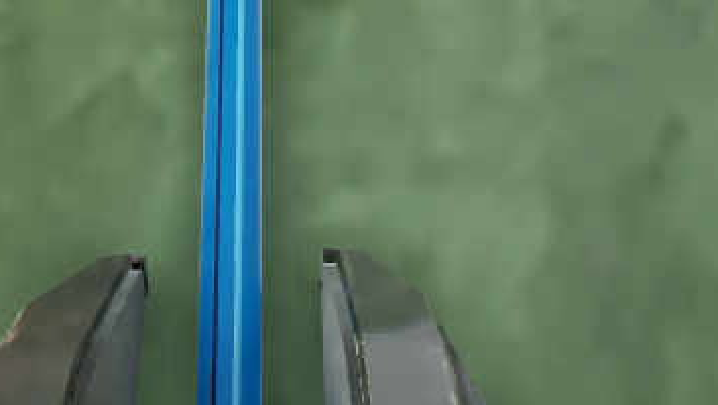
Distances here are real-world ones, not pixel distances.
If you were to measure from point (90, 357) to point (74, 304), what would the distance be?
11 mm

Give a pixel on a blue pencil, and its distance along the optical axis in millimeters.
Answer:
(234, 306), 102 millimeters

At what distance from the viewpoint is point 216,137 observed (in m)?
0.110

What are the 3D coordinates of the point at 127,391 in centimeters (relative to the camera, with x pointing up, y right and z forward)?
(-1.9, -2.3, 9.5)

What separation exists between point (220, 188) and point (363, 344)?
0.036 meters

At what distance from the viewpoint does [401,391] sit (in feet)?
0.243

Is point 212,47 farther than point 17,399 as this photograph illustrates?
Yes

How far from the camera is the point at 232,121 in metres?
0.110

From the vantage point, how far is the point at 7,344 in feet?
0.255

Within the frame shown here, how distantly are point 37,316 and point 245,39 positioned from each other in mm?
46

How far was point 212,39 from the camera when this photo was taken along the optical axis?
0.379 ft

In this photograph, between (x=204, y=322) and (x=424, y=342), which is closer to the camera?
(x=424, y=342)

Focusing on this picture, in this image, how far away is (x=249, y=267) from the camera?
10.5 centimetres

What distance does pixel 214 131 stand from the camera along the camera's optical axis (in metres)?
0.110

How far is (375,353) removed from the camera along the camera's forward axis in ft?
0.253

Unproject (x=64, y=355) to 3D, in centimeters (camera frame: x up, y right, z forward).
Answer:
(-1.2, -2.4, 7.6)

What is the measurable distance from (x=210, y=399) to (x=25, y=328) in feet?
0.079
